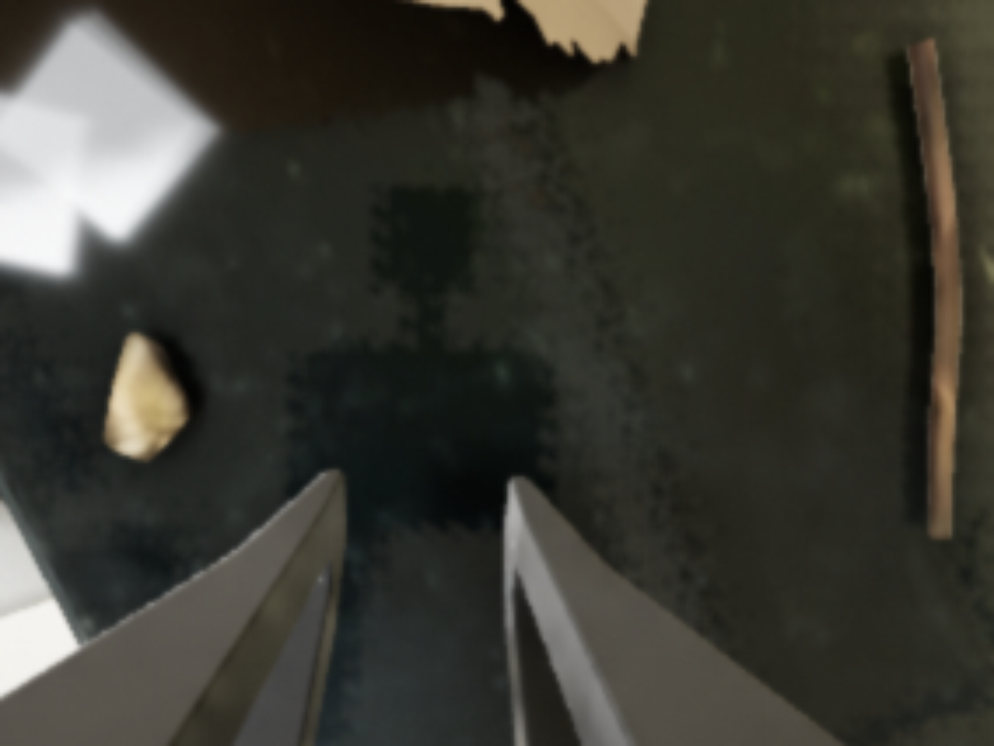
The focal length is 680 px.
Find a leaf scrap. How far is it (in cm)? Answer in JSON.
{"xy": [138, 415], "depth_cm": 13.8}
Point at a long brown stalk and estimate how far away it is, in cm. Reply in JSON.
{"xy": [950, 292], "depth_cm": 14.1}
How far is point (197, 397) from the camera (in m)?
0.144
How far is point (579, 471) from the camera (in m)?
0.150
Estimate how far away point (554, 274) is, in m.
0.142
